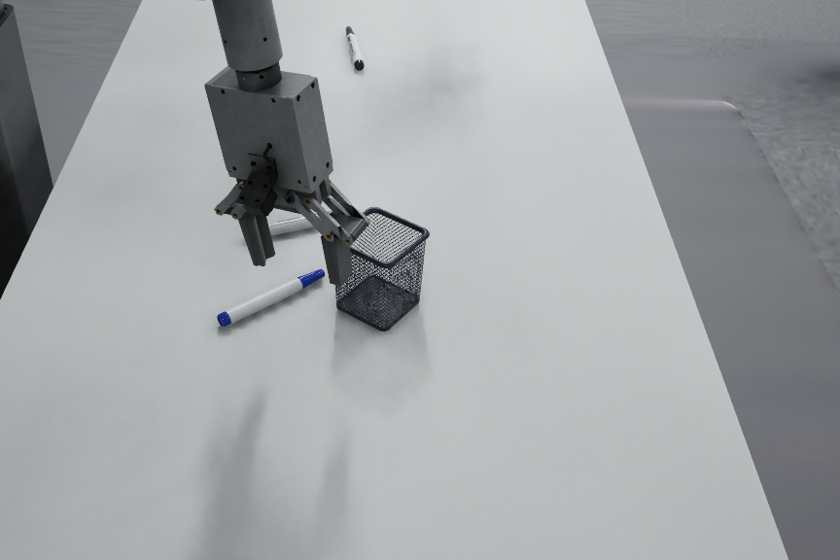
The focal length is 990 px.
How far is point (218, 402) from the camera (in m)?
0.963
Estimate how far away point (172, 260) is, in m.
1.132
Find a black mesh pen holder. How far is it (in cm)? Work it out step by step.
Location: (390, 306)
Edges: (366, 323), (405, 219)
Apparent span = sqrt((405 - 366)^2 + (323 - 219)^2) = 111 px
Real span: about 11.8 cm
Distance = focal length * real span / apparent span = 990 * 11.8 / 111 = 105.2 cm
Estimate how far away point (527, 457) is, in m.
0.923
